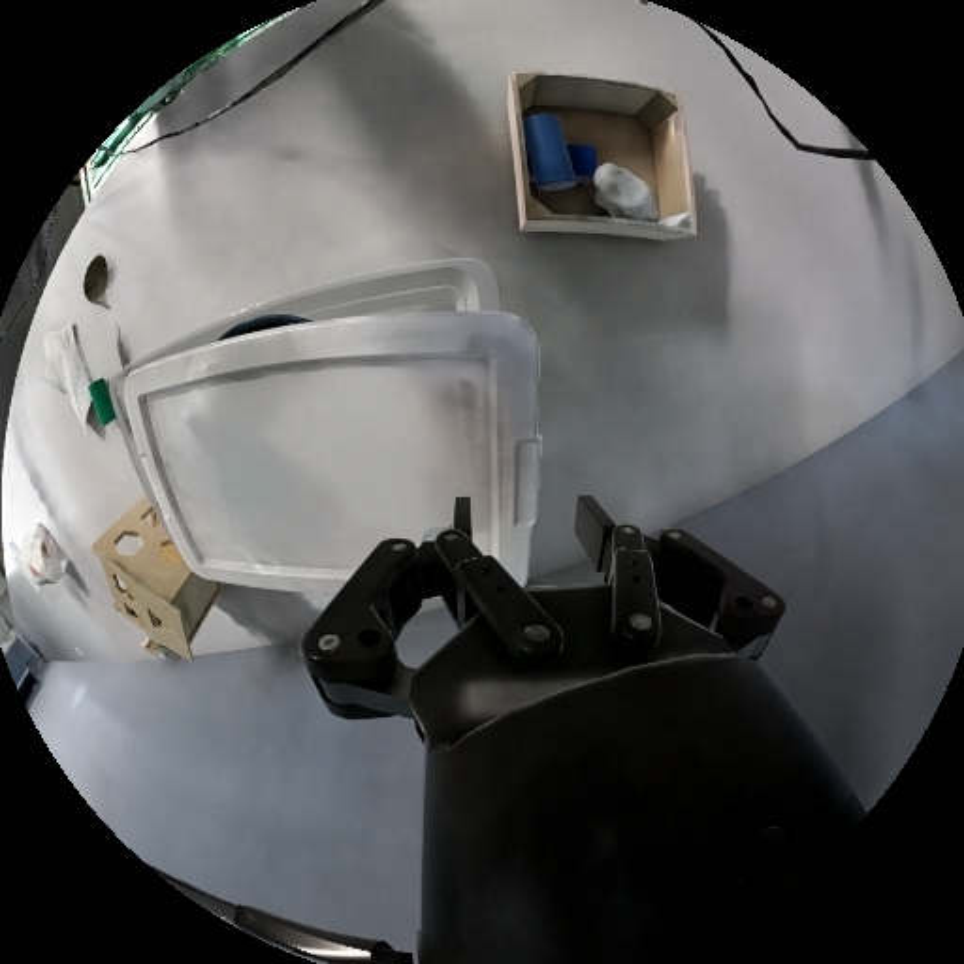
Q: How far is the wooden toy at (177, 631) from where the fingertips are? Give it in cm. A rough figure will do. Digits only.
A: 42
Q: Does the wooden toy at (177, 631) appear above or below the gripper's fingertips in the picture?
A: below
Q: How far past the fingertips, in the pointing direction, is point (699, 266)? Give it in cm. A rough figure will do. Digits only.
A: 14
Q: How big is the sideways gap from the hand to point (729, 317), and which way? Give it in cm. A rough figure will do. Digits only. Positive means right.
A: 24
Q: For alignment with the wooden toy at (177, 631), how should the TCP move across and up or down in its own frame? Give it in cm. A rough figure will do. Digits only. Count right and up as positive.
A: (-38, -19)
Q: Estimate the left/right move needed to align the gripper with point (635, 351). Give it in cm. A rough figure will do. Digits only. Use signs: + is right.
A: 13
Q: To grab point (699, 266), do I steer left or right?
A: right
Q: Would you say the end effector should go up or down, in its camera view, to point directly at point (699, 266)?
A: up
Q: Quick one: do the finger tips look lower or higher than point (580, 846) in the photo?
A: higher
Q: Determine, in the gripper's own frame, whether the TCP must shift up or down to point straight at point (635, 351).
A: up
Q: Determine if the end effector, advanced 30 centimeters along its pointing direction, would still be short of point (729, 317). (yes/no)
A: no
